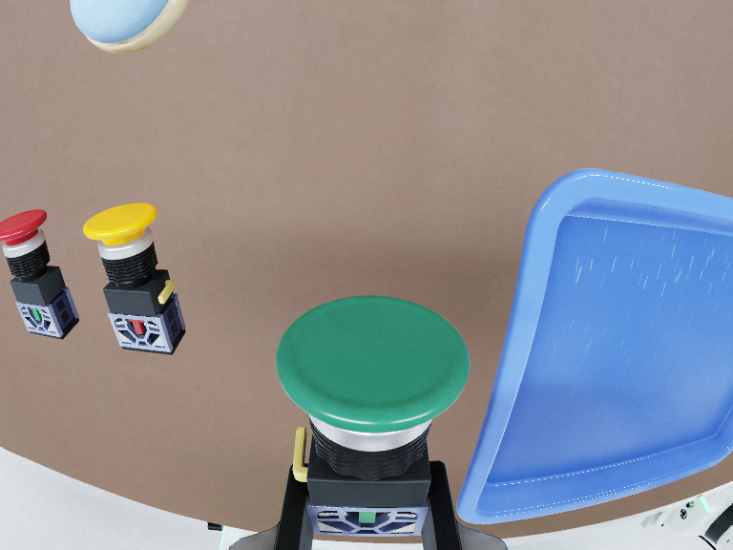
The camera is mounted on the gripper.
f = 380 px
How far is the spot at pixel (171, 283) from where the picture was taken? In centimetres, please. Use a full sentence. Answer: The estimated depth of the spot at pixel (171, 283) from the camera is 18.0 cm.
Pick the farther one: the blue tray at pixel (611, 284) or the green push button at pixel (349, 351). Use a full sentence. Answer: Of the blue tray at pixel (611, 284) and the green push button at pixel (349, 351), the one with the larger depth is the blue tray.
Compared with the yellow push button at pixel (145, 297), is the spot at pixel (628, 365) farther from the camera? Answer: Yes.
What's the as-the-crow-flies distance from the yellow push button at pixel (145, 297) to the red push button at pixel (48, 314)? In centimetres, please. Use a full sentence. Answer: The distance from the yellow push button at pixel (145, 297) to the red push button at pixel (48, 314) is 8.5 cm.
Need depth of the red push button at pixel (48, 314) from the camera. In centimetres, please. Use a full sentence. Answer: Along the camera's viewing axis, the red push button at pixel (48, 314) is 17.4 cm out.
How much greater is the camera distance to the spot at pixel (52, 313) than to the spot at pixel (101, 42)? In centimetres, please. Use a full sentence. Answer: Compared with the spot at pixel (101, 42), the spot at pixel (52, 313) is farther from the lens by 4.9 cm.
